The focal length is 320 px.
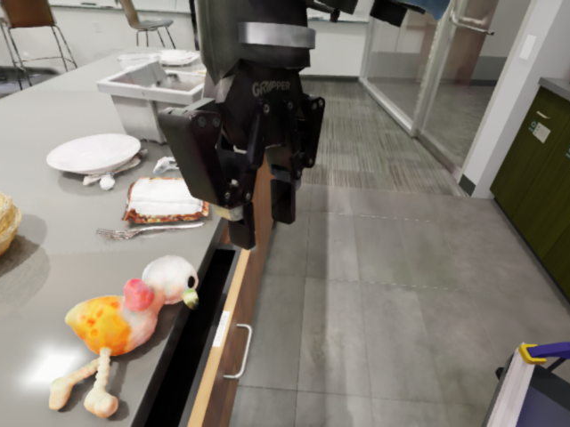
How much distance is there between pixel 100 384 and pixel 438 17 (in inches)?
19.93

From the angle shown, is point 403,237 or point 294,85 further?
point 403,237

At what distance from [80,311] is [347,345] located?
1245 millimetres

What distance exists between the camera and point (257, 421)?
120.5 centimetres

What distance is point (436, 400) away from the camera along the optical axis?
1.254 metres

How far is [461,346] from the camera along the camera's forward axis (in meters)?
1.438

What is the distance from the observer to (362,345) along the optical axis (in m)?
1.443

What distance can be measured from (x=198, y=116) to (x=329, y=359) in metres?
1.428

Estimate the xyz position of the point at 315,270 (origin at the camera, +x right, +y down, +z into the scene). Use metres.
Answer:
(0.178, 0.327, 1.801)

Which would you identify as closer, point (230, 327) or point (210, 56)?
point (210, 56)

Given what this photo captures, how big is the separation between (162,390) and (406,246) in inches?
68.19

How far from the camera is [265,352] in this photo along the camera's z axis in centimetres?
141.8

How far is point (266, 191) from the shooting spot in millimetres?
1570

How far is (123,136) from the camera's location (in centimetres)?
93.9

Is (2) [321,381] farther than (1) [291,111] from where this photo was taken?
Yes

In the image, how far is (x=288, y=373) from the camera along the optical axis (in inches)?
52.99

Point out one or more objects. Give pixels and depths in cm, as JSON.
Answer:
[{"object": "white plate", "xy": [80, 155], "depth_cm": 90.0}]

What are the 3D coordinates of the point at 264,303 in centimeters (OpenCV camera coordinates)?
(-10.2, 45.9, 162.3)
